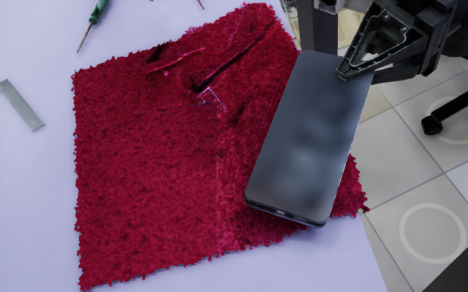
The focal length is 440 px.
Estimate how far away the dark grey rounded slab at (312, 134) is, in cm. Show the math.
Actual span ≈ 7.2 cm
Opposite edges: (272, 121), (350, 146)
Apparent span = sqrt((350 - 272)^2 + (146 - 121)^2) = 82 px
Depth = focal length * actual span / apparent span = 440 * 7.2 / 82 = 38.6 cm
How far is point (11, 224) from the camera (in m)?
0.45
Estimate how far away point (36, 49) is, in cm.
56.0
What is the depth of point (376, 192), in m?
1.28
